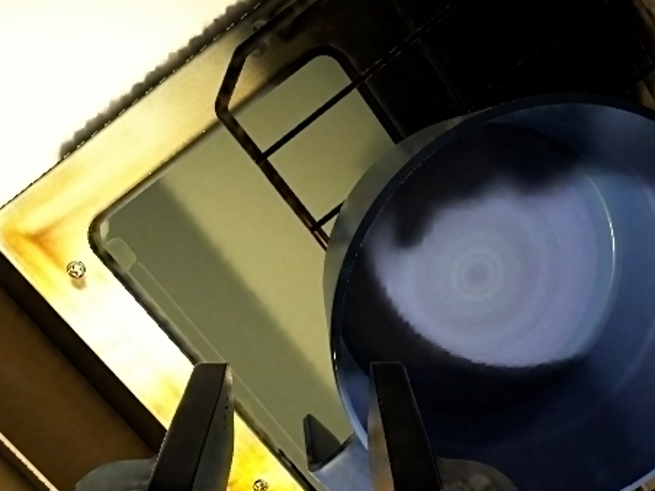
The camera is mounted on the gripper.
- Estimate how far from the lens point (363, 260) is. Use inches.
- Maybe 6.9 in.
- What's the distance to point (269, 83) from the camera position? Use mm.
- I'd estimate 236 mm.
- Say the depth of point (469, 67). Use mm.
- Around 245 mm.
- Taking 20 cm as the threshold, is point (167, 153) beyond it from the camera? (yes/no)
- yes
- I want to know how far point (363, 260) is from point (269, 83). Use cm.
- Close to 10.2 cm.
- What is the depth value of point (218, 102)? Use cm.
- 15.1 cm or so.
